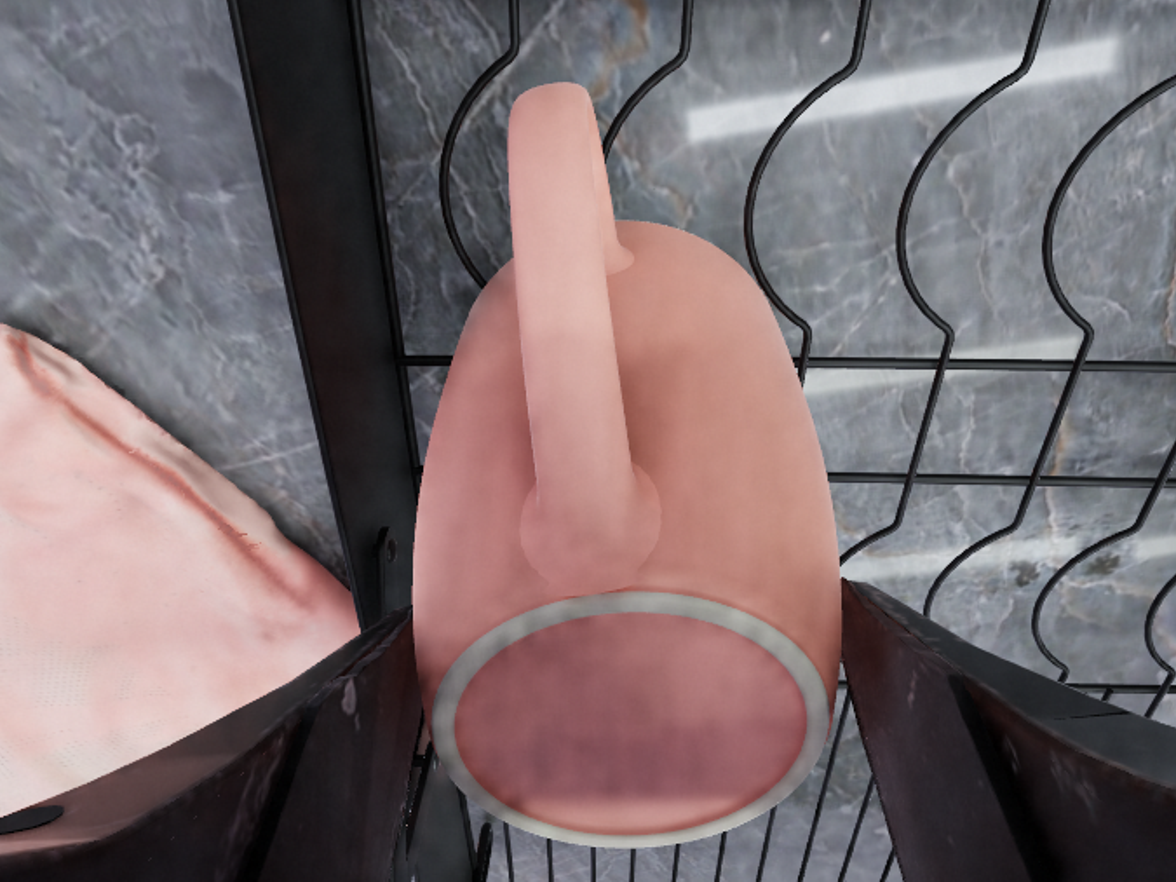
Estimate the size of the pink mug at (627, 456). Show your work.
Actual size ≈ 11.8 cm
Opposite edges: (627, 219), (627, 846)
Apparent size = 846 − 219 = 627 px
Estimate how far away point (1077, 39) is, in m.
0.184
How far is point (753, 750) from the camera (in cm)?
11.6
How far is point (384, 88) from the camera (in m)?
0.191
